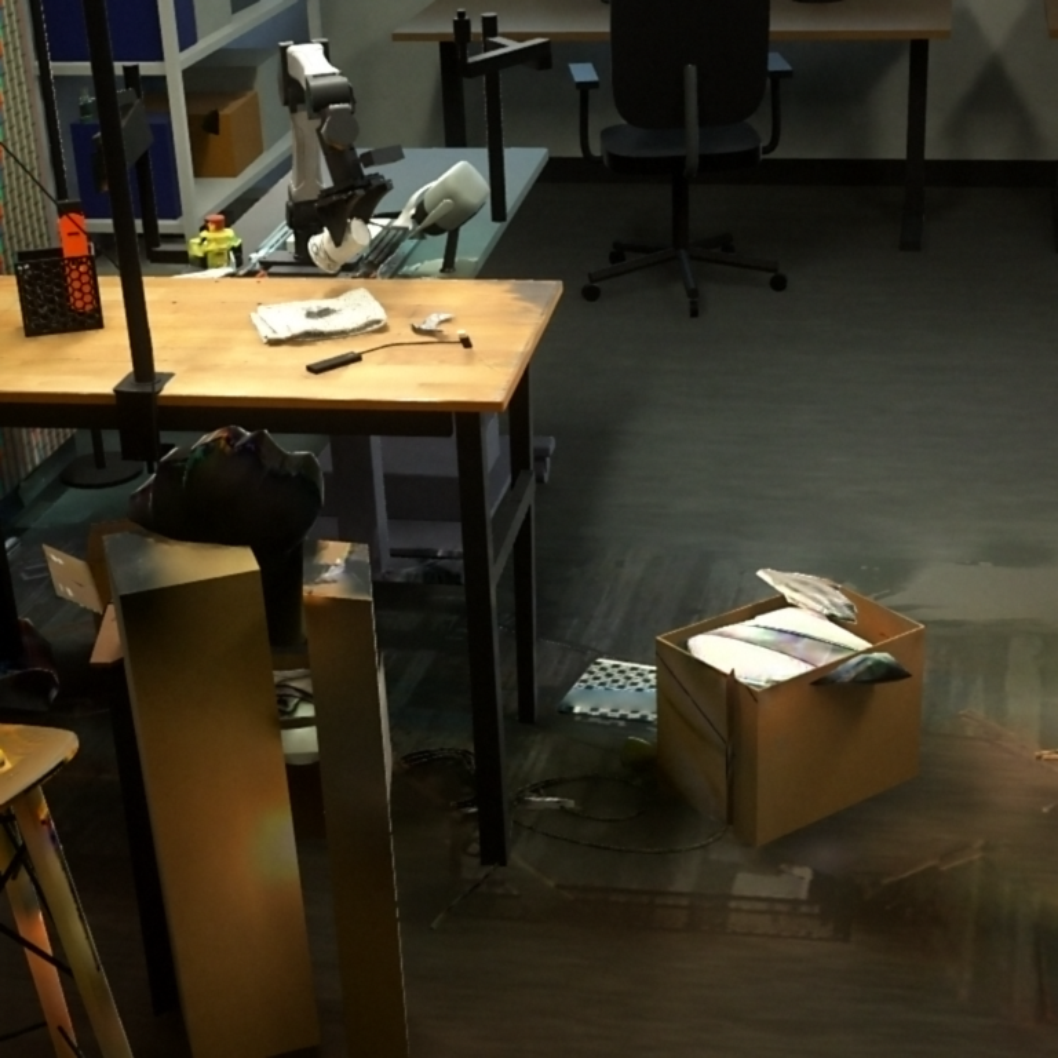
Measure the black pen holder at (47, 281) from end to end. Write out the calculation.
Physical size ≈ 15.2 cm
Edges: (53, 246), (63, 333)
Size in the image = √((63 - 53)² + (333 - 246)²) = 88 px
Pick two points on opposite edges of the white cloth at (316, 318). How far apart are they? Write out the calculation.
Physical size ≈ 22.0 cm
Edges: (256, 330), (382, 307)
Size in the image = √((382 - 256)² + (330 - 307)²) = 128 px
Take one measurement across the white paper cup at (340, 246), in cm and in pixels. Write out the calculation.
Physical size ≈ 11.2 cm
Edges: (312, 259), (371, 234)
Size in the image = √((371 - 312)² + (259 - 234)²) = 64 px
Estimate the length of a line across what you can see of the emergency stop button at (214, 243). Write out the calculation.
Physical size ≈ 10.6 cm
Edges: (212, 215), (216, 268)
Size in the image = √((216 - 212)² + (268 - 215)²) = 53 px
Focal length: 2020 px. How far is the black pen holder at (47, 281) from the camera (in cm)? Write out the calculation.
Depth = focal length · physical size / size in the image = 2020 · 15.2 / 88 = 348.9 cm
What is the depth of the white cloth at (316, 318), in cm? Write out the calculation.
Depth = focal length · physical size / size in the image = 2020 · 22.0 / 128 = 347.2 cm
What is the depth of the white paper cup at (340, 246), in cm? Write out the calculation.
Depth = focal length · physical size / size in the image = 2020 · 11.2 / 64 = 353.5 cm
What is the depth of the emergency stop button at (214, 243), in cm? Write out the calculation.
Depth = focal length · physical size / size in the image = 2020 · 10.6 / 53 = 404.0 cm
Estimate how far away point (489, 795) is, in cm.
341.7
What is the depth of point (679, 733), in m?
3.581
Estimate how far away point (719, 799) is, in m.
3.539
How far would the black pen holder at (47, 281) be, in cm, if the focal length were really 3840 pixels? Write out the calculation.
Depth = focal length · physical size / size in the image = 3840 · 15.2 / 88 = 663.3 cm
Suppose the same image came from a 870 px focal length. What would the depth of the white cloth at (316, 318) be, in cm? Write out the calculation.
Depth = focal length · physical size / size in the image = 870 · 22.0 / 128 = 149.5 cm
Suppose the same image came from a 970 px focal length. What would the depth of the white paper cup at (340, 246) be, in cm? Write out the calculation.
Depth = focal length · physical size / size in the image = 970 · 11.2 / 64 = 169.8 cm
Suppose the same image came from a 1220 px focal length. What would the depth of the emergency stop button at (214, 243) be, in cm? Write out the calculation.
Depth = focal length · physical size / size in the image = 1220 · 10.6 / 53 = 244.0 cm
